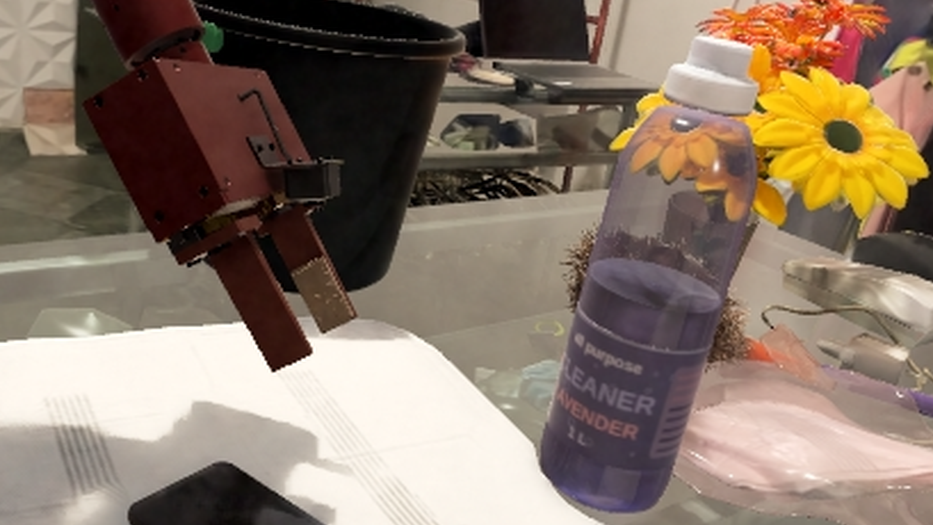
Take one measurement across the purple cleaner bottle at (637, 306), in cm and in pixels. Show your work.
Physical size: about 7.4 cm
Edge pixels: (581, 290), (715, 328)
Apparent size = sqrt((715 - 581)^2 + (328 - 290)^2) = 139 px
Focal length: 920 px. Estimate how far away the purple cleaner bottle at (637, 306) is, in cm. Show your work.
Depth = focal length * physical size / apparent size = 920 * 7.4 / 139 = 49.0 cm
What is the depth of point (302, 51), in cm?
65.8
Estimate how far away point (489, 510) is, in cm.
52.3
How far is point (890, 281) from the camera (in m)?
0.884
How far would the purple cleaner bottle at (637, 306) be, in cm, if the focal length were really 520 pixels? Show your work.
Depth = focal length * physical size / apparent size = 520 * 7.4 / 139 = 27.7 cm
